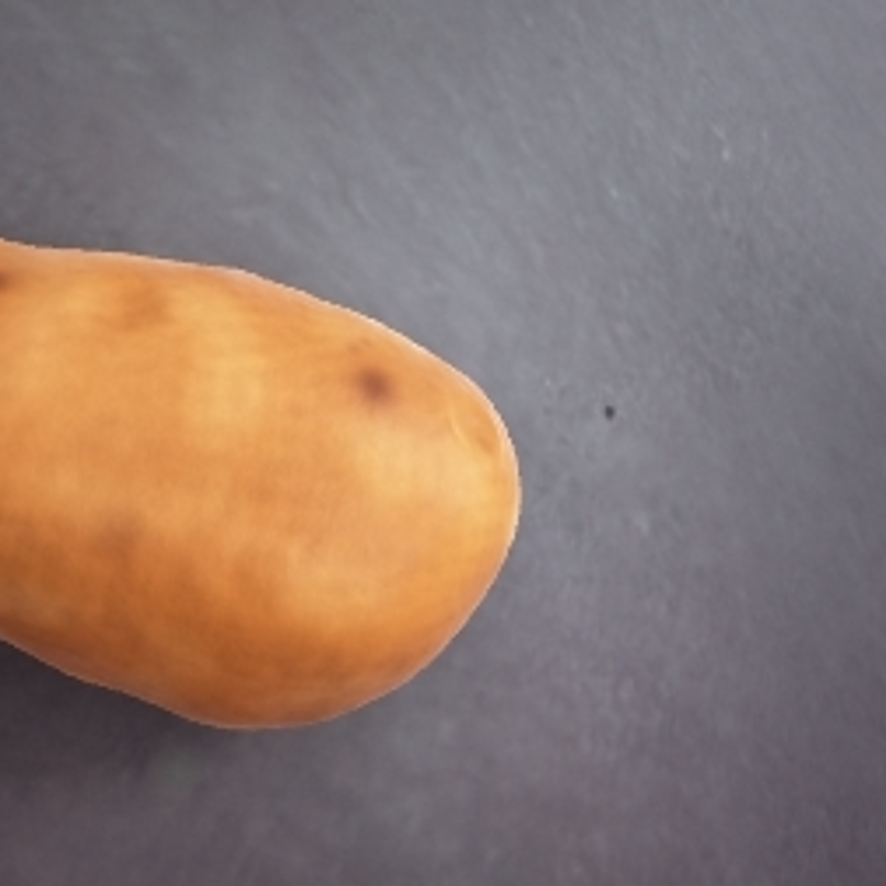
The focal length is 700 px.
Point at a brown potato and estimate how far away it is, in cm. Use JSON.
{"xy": [246, 471], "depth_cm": 8.1}
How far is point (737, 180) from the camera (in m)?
0.24
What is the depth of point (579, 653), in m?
0.15
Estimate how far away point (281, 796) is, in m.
0.12
